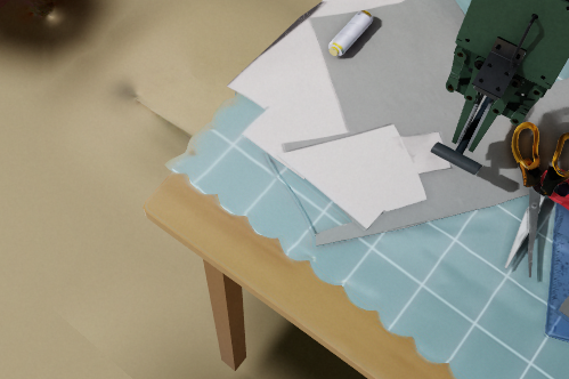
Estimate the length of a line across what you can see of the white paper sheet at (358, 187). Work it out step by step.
True span ≈ 9.9 cm
Opposite edges: (336, 140), (374, 220)
Span in the image = √((374 - 336)² + (220 - 140)²) = 89 px
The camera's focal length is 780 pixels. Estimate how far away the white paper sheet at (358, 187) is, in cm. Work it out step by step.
Depth = focal length × true span / span in the image = 780 × 9.9 / 89 = 86.8 cm
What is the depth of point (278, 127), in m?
0.864
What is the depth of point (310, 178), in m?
0.831
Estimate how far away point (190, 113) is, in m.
1.819
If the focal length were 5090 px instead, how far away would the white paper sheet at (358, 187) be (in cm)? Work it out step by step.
Depth = focal length × true span / span in the image = 5090 × 9.9 / 89 = 566.2 cm
